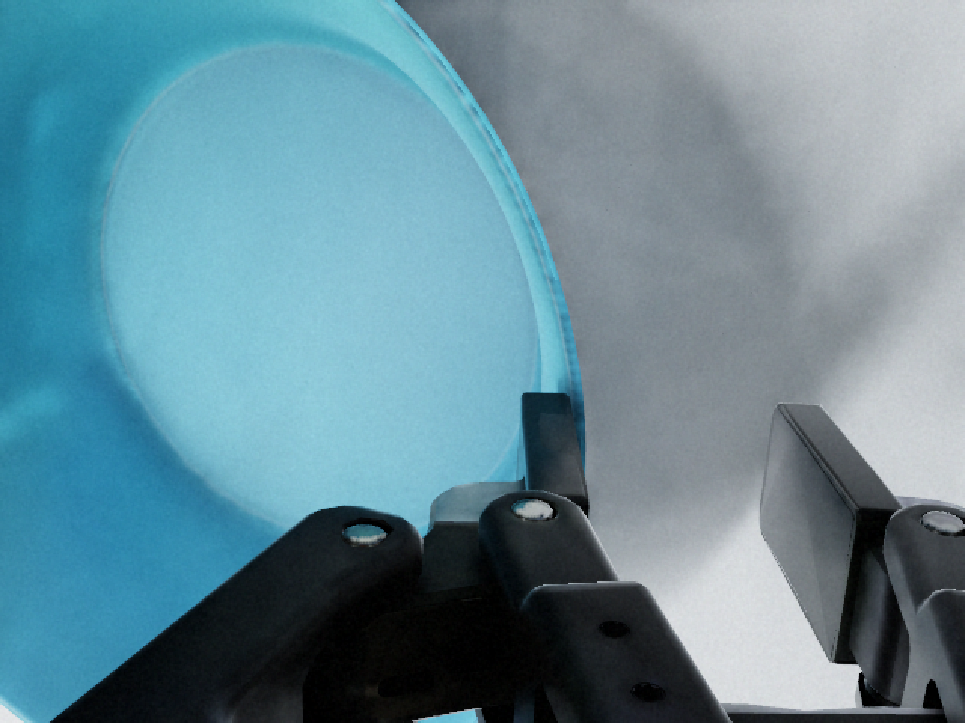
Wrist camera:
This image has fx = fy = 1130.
<question>How far forward until the jaws are level with pixel (867,256) in metres?</question>
<answer>0.046</answer>
<question>Is pixel (676,297) inside 0.036m of the manipulator's finger tips?</question>
<answer>no</answer>
<question>Is 0.05m more than the distance from the fingertips to pixel (824,47)?</question>
<answer>no</answer>
